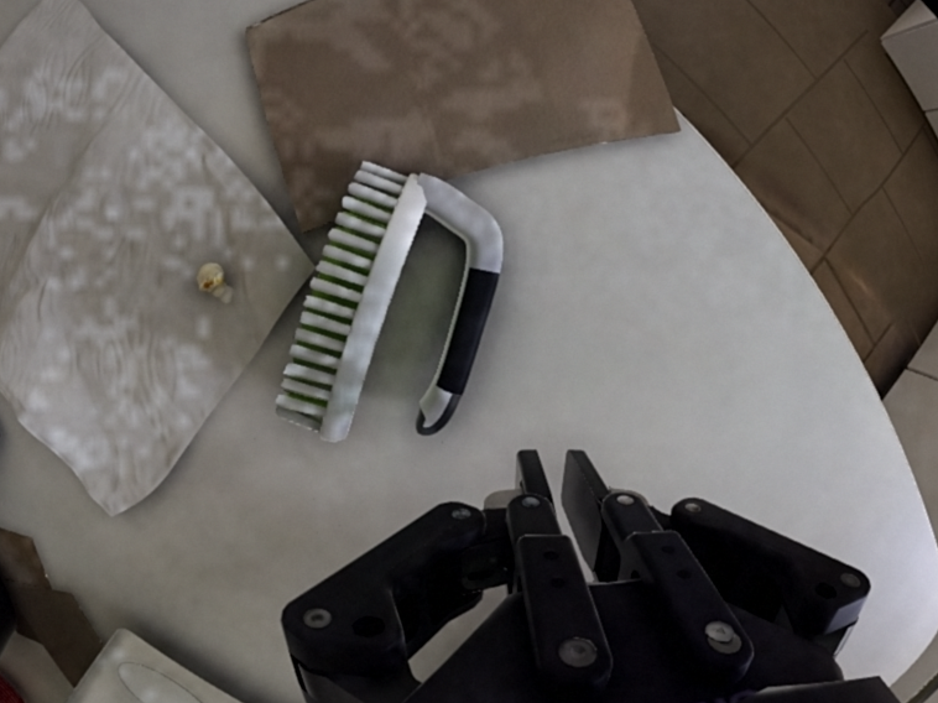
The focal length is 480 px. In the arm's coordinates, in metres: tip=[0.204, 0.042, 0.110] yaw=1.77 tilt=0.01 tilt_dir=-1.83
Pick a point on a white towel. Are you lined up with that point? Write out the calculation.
White towel: at (43, 224)
Where the gripper would land: (532, 433)
Error right in the image ~ -0.253 m
Error up in the image ~ 0.111 m
Image right, in the arm's axes = (cos(yaw), sin(yaw)) = (cos(1.77), sin(1.77)) = (-0.198, 0.980)
Image up, in the arm's axes = (-sin(yaw), cos(yaw)) = (-0.980, -0.198)
Move = error right * image right + error up * image up = -0.253 * (-0.198, 0.980) + 0.111 * (-0.980, -0.198) = (-0.059, -0.270) m
New position = tip + move = (0.204, 0.042) + (-0.059, -0.270) = (0.145, -0.228) m
Length of the move = sqrt((-0.059)**2 + (-0.270)**2) = 0.276 m
Lined up (within 0.02 m)? 0.276 >= 0.02, so no
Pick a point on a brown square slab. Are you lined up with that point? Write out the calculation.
Brown square slab: at (395, 98)
Where the gripper would land: (532, 433)
Error right in the image ~ -0.061 m
Error up in the image ~ 0.141 m
Image right, in the arm's axes = (cos(yaw), sin(yaw)) = (cos(1.77), sin(1.77)) = (-0.198, 0.980)
Image up, in the arm's axes = (-sin(yaw), cos(yaw)) = (-0.980, -0.198)
Move = error right * image right + error up * image up = -0.061 * (-0.198, 0.980) + 0.141 * (-0.980, -0.198) = (-0.126, -0.088) m
New position = tip + move = (0.204, 0.042) + (-0.126, -0.088) = (0.078, -0.046) m
Length of the move = sqrt((-0.126)**2 + (-0.088)**2) = 0.154 m
Lined up (within 0.02 m)? 0.154 >= 0.02, so no
